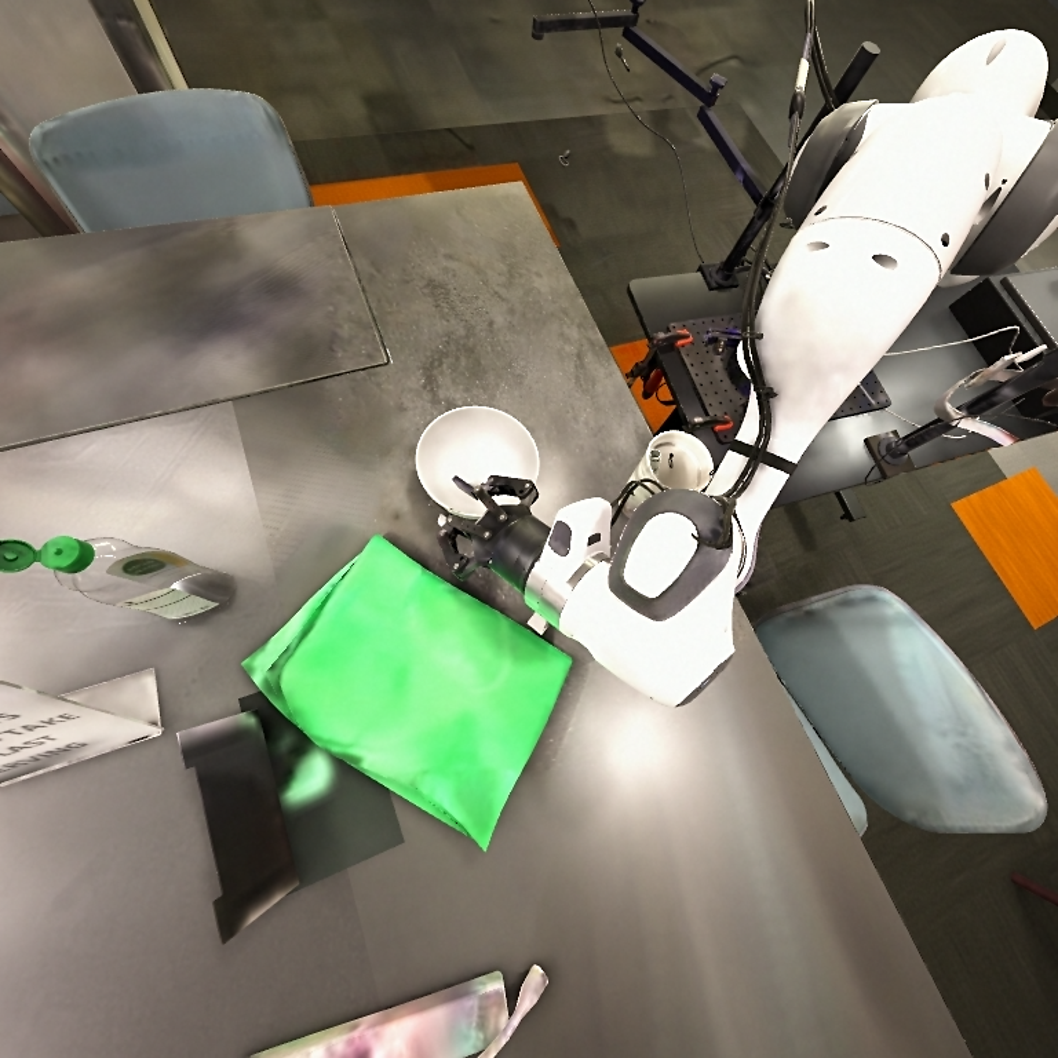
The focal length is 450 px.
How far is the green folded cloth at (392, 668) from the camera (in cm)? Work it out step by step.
True size ≈ 34.4 cm
Edge pixels: (300, 609), (529, 756)
Size in pixels = √((529 - 300)² + (756 - 609)²) = 272 px
Depth = focal length · true size / size in pixels = 450 · 34.4 / 272 = 56.9 cm
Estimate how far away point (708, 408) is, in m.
0.931
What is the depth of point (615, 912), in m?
0.538
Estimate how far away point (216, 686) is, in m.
0.550
